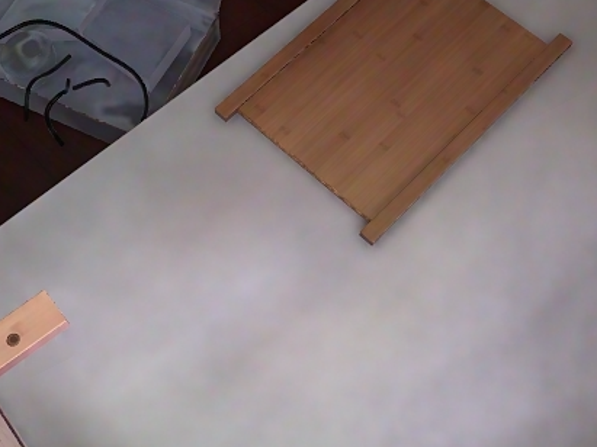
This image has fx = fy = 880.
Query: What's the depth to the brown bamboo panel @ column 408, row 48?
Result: 981 mm
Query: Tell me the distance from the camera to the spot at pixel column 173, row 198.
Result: 905 mm
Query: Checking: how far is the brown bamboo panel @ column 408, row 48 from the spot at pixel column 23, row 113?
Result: 712 mm
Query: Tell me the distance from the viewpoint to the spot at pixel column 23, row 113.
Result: 1411 mm
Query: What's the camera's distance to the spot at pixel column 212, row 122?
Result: 943 mm
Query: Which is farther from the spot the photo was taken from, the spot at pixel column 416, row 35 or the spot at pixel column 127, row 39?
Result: the spot at pixel column 127, row 39
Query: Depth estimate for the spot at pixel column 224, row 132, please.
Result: 938 mm
